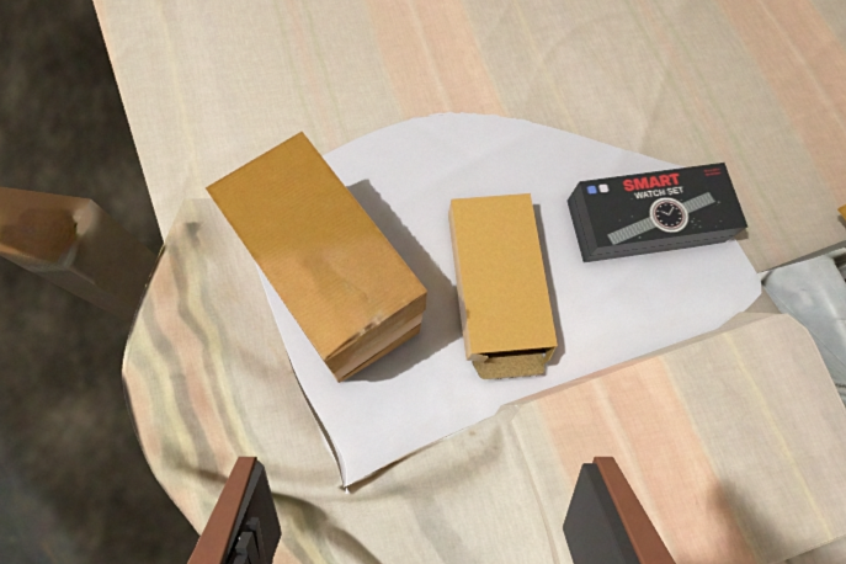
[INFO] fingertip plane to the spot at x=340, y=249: 13.8 inches.
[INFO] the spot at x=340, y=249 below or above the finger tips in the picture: Above.
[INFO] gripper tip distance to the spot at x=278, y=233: 15.3 inches.
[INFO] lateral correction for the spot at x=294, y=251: Left.
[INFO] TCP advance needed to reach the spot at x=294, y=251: 13.7 inches.
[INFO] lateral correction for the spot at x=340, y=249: Left.
